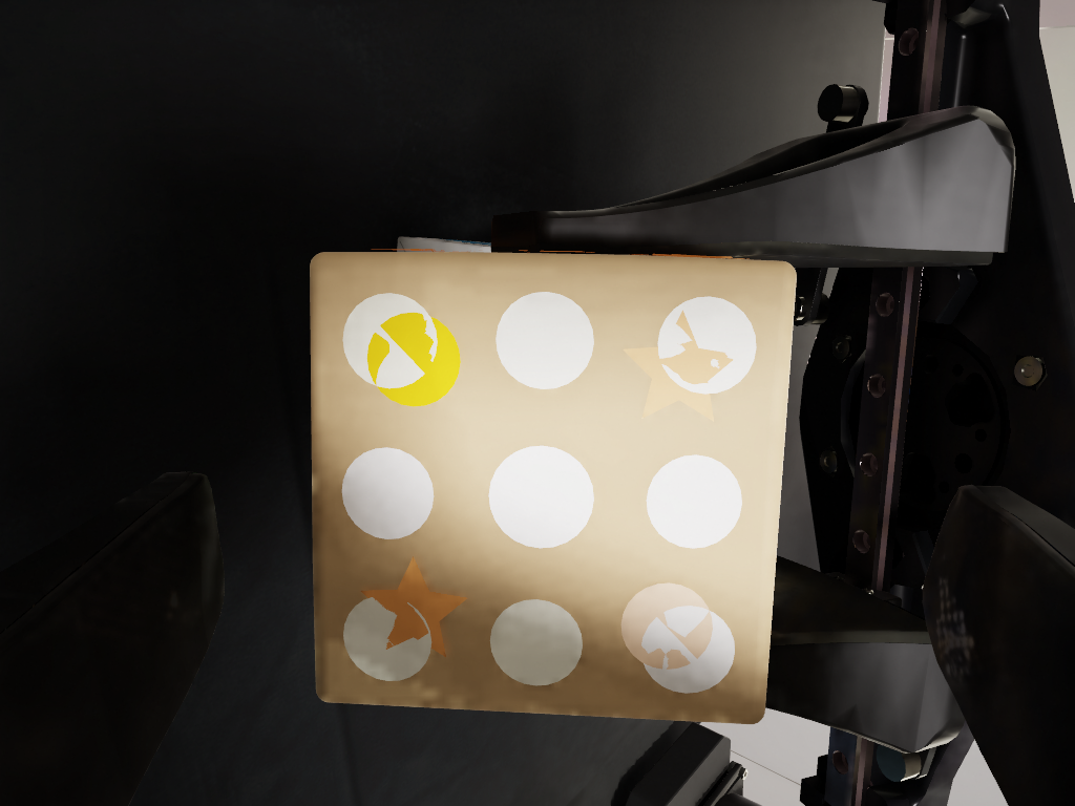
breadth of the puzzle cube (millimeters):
55
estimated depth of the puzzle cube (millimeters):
102
